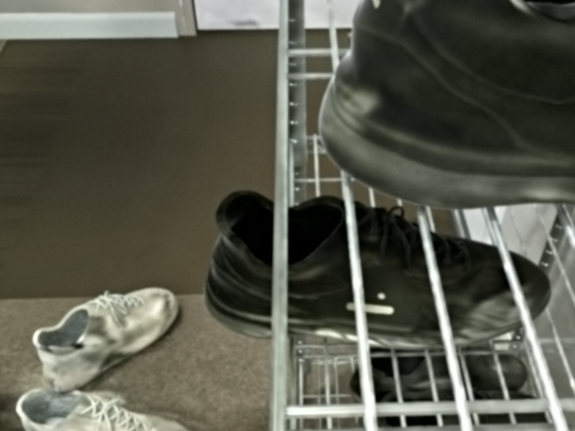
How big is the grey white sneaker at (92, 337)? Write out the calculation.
True span: about 27.9 cm
Endpoints: (42, 369), (169, 291)
Span in the image = sqrt((169 - 42)^2 + (369 - 291)^2) = 149 px
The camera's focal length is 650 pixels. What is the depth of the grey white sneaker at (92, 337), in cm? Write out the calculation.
Distance from the camera = focal length * true span / span in the image = 650 * 27.9 / 149 = 121.7 cm
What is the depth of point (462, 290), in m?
0.549
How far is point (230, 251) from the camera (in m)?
0.533
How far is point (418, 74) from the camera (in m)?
0.233
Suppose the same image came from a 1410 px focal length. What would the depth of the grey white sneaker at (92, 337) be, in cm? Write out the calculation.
Distance from the camera = focal length * true span / span in the image = 1410 * 27.9 / 149 = 264.0 cm
